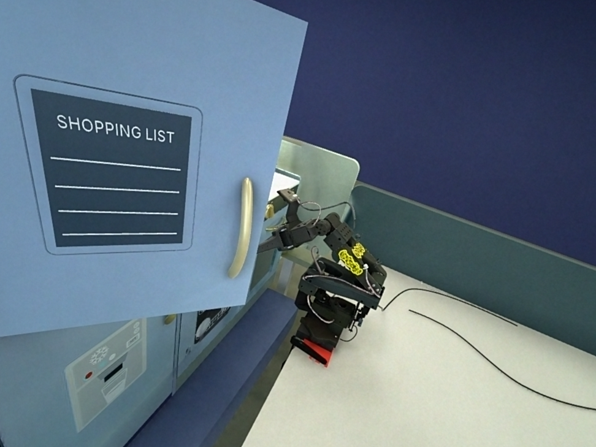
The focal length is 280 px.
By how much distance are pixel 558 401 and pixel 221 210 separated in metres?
0.788

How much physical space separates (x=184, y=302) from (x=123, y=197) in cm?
13.8

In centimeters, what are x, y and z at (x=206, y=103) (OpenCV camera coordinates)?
(-7.3, -9.6, 22.7)

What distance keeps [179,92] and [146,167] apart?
6.5 cm

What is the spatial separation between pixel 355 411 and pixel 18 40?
573 mm

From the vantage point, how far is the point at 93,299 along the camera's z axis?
27.3 cm

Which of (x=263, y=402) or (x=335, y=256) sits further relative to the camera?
(x=263, y=402)

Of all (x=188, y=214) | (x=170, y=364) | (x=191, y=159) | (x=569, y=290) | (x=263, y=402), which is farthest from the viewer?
(x=263, y=402)

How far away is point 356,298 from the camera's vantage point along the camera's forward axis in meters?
0.502

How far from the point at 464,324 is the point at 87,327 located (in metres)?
0.803

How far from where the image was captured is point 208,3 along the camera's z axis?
19.6 cm

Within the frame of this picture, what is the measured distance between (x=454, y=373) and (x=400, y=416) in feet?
0.614

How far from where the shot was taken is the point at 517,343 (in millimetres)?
718

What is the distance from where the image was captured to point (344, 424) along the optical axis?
44.4 cm

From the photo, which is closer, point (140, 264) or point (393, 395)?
point (140, 264)

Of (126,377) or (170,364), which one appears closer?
(126,377)

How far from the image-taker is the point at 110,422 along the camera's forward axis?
1.589 ft

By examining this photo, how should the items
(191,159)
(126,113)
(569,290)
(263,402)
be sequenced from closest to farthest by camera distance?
(126,113)
(191,159)
(569,290)
(263,402)

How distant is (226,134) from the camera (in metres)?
0.245

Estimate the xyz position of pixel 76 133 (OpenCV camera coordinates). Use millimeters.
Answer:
(-157, -64, 203)

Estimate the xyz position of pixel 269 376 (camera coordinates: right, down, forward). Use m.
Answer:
(-0.129, 0.690, 1.286)

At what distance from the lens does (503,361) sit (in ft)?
2.129

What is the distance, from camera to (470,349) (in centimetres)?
65.7
